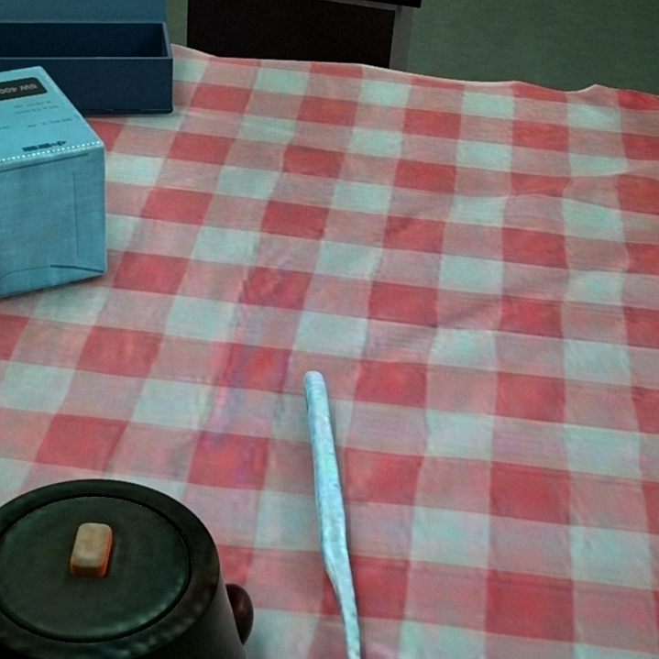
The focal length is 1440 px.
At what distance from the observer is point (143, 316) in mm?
644

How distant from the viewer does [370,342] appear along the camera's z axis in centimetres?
64.2

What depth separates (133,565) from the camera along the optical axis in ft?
1.454

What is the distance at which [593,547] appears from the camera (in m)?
0.547

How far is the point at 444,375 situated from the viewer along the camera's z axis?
0.627m

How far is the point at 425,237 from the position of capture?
0.717 meters

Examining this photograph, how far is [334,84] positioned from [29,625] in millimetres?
490

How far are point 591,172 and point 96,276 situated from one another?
0.281 m

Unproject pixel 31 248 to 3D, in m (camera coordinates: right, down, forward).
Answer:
(-0.132, -0.036, 0.635)

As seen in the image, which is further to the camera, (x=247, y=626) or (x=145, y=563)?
(x=247, y=626)

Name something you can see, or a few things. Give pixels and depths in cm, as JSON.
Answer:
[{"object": "light blue toothbrush", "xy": [323, 463], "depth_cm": 55.0}]

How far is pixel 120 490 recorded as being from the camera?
1.551ft

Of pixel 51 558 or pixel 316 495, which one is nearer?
pixel 51 558

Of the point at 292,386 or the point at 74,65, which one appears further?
the point at 74,65

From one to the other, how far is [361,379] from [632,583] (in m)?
0.150

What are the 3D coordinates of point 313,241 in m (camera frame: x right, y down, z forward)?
(-0.008, -0.043, 0.706)

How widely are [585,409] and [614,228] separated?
0.154m

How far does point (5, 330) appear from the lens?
62.8 centimetres
